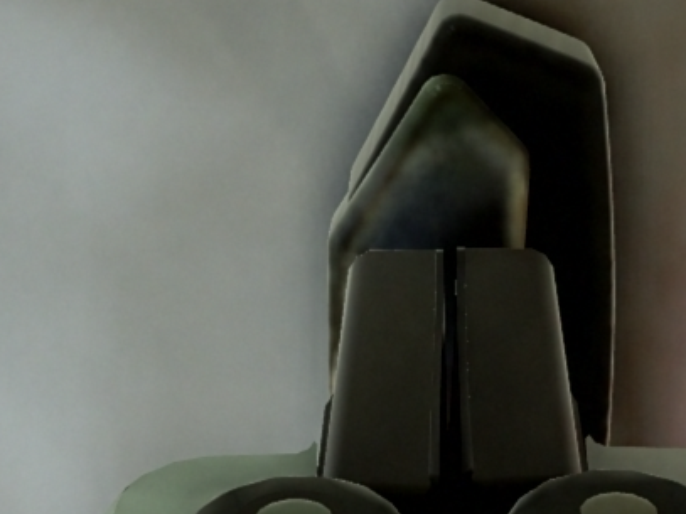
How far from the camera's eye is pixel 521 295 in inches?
4.88

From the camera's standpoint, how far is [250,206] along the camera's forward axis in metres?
0.163

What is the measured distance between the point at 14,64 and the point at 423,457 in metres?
0.071

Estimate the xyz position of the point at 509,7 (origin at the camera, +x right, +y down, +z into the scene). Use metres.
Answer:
(0.014, -0.021, 0.156)

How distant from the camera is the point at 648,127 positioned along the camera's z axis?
15.8cm

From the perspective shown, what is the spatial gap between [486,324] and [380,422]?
15 mm

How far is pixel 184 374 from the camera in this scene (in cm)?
16.8

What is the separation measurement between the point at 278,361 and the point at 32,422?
0.92 inches

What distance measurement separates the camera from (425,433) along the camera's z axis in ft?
0.348

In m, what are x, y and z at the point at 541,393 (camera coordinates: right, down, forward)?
(0.012, 0.008, 0.110)

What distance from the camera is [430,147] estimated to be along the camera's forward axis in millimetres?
142

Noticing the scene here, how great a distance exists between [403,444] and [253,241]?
61 millimetres

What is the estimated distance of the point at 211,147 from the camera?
0.529ft

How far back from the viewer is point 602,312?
0.483ft

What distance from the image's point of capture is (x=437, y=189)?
14.2cm

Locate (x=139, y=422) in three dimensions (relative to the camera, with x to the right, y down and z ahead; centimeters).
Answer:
(-1.9, 1.5, 16.9)
